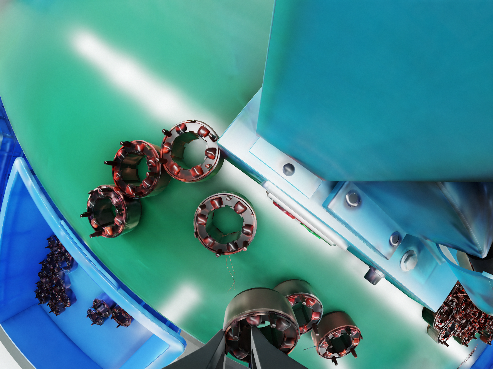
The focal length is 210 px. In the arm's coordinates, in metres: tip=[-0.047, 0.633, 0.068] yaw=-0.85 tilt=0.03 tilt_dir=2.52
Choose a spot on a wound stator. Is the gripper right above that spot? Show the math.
Wound stator: at (205, 232)
Going straight down, the gripper lands at: (243, 283)
Gap right in the picture ≈ -0.028 m
Gap up in the picture ≈ 0.059 m
Picture right, in the arm's axes = (cos(yaw), sin(yaw)) = (cos(-0.85), sin(-0.85)) = (0.660, -0.751)
Picture up, in the arm's axes = (-sin(yaw), cos(yaw)) = (0.751, 0.660)
Move = gap right · picture right + gap up · picture up = -0.028 · (0.660, -0.751) + 0.059 · (0.751, 0.660) = (0.026, 0.060) m
Goal = tip + move = (-0.047, 0.633) + (0.026, 0.060) = (-0.021, 0.693) m
Distance to move = √(0.026² + 0.060²) = 0.065 m
Lined up (within 0.02 m)? 0.065 ≥ 0.02, so no
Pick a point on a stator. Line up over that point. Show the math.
Stator: at (340, 333)
Going straight down, the gripper lands at: (243, 283)
Gap right in the picture ≈ 0.093 m
Gap up in the picture ≈ -0.046 m
Picture right, in the arm's axes = (cos(yaw), sin(yaw)) = (cos(-0.85), sin(-0.85)) = (0.660, -0.751)
Picture up, in the arm's axes = (-sin(yaw), cos(yaw)) = (0.751, 0.660)
Move = gap right · picture right + gap up · picture up = 0.093 · (0.660, -0.751) + (-0.046) · (0.751, 0.660) = (0.027, -0.100) m
Goal = tip + move = (-0.047, 0.633) + (0.027, -0.100) = (-0.020, 0.533) m
Distance to move = √(0.027² + (-0.100)²) = 0.104 m
Lined up before the move (within 0.02 m)? 0.104 ≥ 0.02, so no
